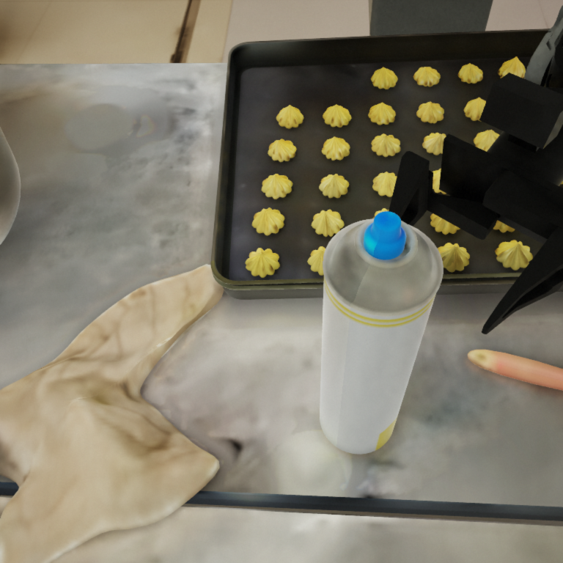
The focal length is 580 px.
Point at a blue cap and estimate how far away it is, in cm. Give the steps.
Pixel: (380, 243)
Endpoints: (364, 235), (405, 235)
Apparent size = 405 − 364 = 41 px
True size ≈ 2.1 cm
Distance = focal length × true size ÷ apparent size = 580 × 2.1 ÷ 41 = 29.7 cm
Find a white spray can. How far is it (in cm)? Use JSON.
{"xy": [395, 296], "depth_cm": 30.3}
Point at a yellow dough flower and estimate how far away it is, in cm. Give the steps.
Pixel: (279, 154)
Endpoints: (269, 147), (295, 153)
Apparent size = √((295 − 269)² + (153 − 147)²) = 27 px
True size ≈ 3.2 cm
Distance = focal length × true size ÷ apparent size = 580 × 3.2 ÷ 27 = 68.7 cm
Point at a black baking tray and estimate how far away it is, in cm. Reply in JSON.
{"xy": [243, 290], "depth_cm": 56.4}
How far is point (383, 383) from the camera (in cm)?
37.6
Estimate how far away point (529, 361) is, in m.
0.522
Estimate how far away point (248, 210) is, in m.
0.643
